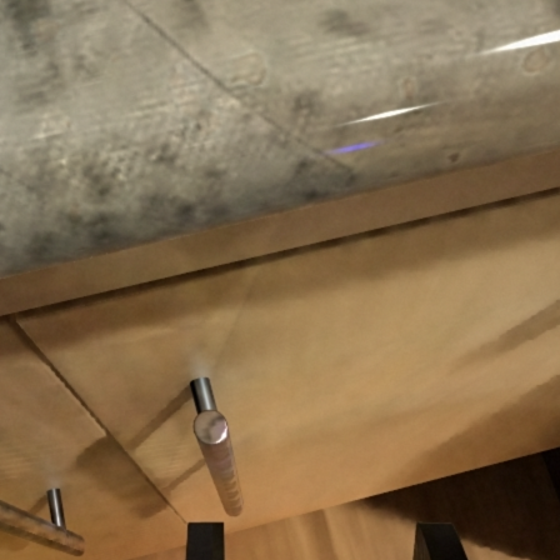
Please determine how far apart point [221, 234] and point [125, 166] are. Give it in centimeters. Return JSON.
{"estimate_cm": 9.6}
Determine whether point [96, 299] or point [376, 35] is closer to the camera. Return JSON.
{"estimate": "point [376, 35]"}
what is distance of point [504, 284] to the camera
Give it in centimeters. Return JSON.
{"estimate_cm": 28.6}
